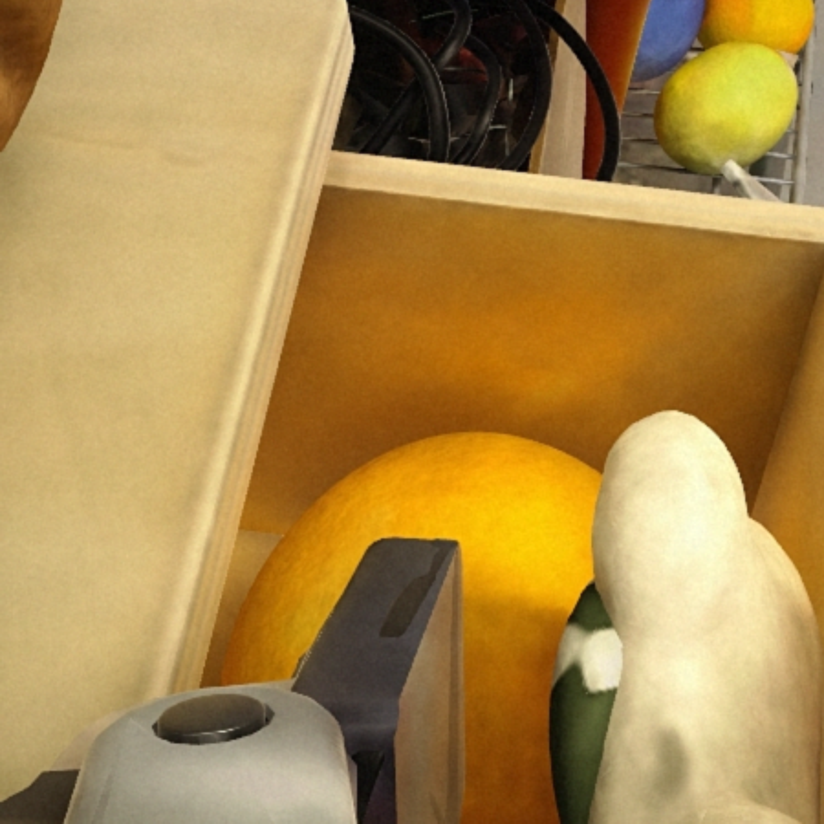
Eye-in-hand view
Depth of the spot at (238, 286) from the viewer? Measure in cm. A rough figure will do. Digits only.
13

Depth of the spot at (162, 65) from the viewer? Measure in cm. A rough figure will do. Digits only.
15

Left or right: which way must the jaws travel to line up with the spot at (162, 65)?
left

how far left right up down to get on the spot at (238, 286)
Measure in cm. A rough figure will do.
left: 4, up: 3

How much should the hand move up or down, in its own frame, to line up with the spot at (162, 65)? Measure in cm. A rough figure will do.
up: 5

